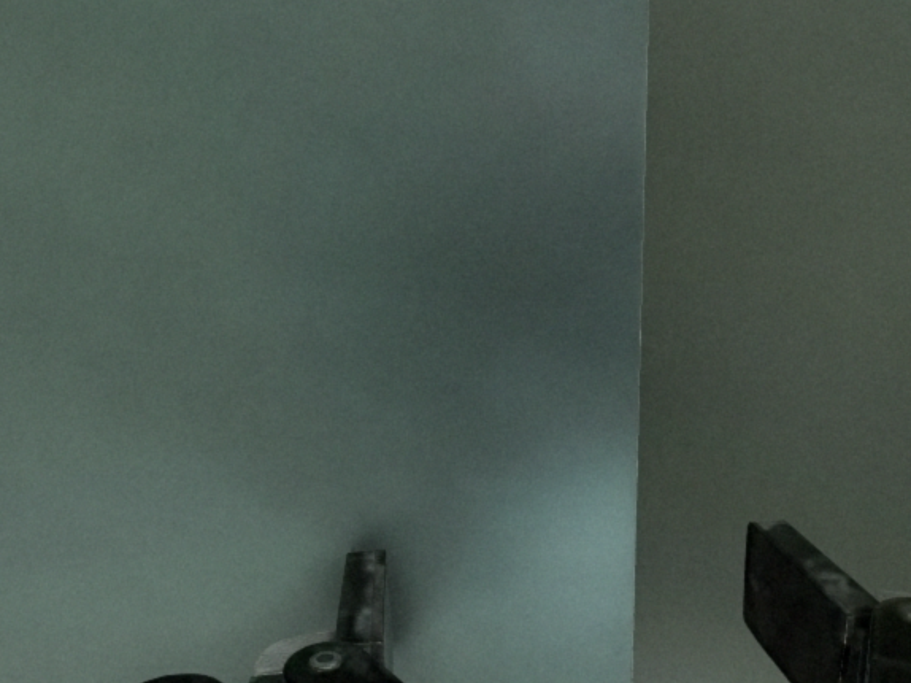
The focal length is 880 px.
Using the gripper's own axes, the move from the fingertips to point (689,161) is 7 centimetres right, 8 centimetres up and 14 centimetres forward.
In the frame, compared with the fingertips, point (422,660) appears lower.
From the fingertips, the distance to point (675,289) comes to 16 centimetres.
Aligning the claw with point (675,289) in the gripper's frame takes 7 centimetres right and 4 centimetres up.
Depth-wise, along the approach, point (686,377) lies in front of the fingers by 14 centimetres.
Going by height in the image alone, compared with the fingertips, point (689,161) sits higher.
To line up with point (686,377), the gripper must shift right.
